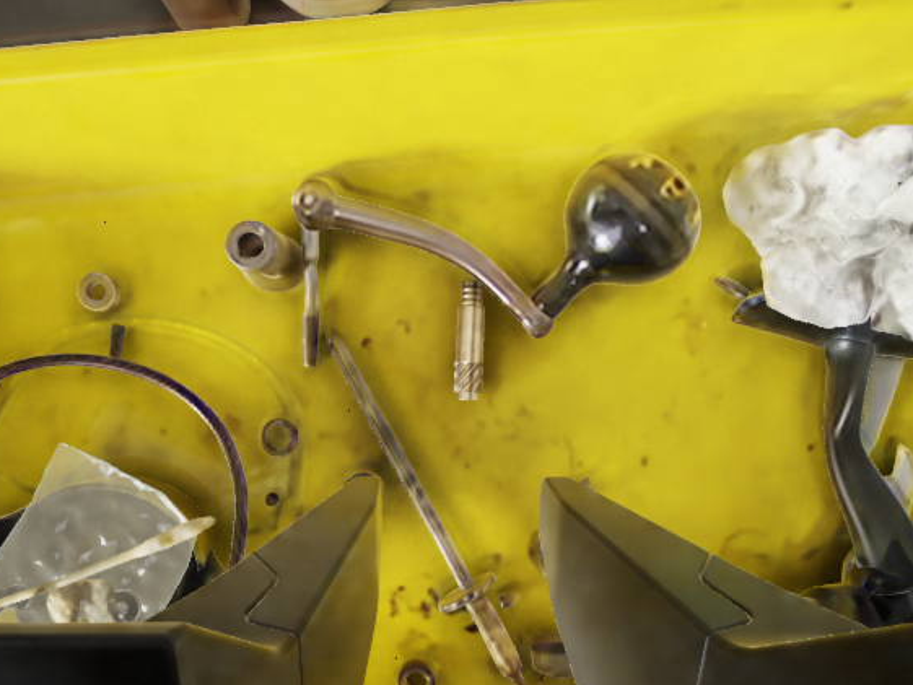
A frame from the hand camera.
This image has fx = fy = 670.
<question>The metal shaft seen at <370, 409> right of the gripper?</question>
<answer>no</answer>
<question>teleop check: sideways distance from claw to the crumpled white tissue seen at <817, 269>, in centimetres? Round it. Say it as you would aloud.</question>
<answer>right nine centimetres</answer>
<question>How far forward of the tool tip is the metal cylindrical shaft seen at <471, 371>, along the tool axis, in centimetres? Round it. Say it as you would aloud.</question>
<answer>eight centimetres</answer>
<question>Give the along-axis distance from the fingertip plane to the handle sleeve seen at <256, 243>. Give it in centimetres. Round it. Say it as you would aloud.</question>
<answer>eight centimetres</answer>
